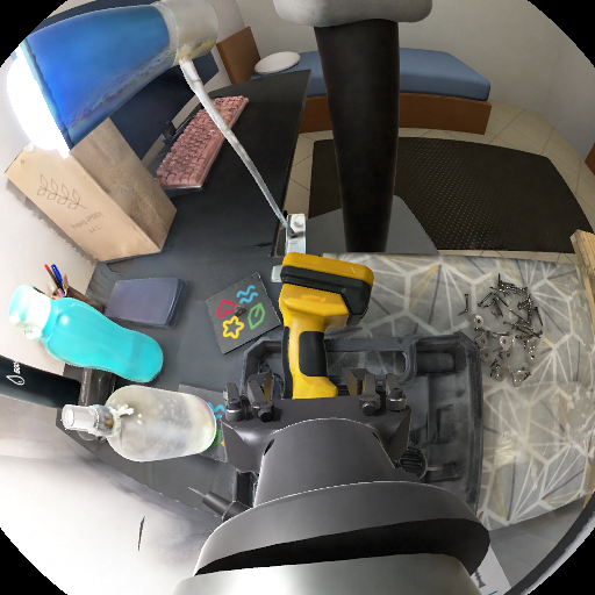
Out of the frosted bottle at (165,435) and the surface at (134,276), the one further from the camera is the surface at (134,276).
Of the desk lamp at (131,70) and the turquoise water bottle at (74,335), the shallower in depth is the desk lamp.
The frosted bottle at (165,435) lies at a distance from the surface at (171,359) of about 16.1 centimetres.
The brown paper bag at (117,191) and the turquoise water bottle at (74,335) are 23.6 centimetres apart.
Of the brown paper bag at (117,191) and the yellow cordless drill at (310,367), nearest the camera position is the yellow cordless drill.
Looking through the camera, the surface at (322,339) is about 23.5 centimetres away.
Along the camera's viewing axis, the surface at (315,386) is 21.4 centimetres out.
In this image, the depth of the surface at (579,295) is roughly 23.0 centimetres.
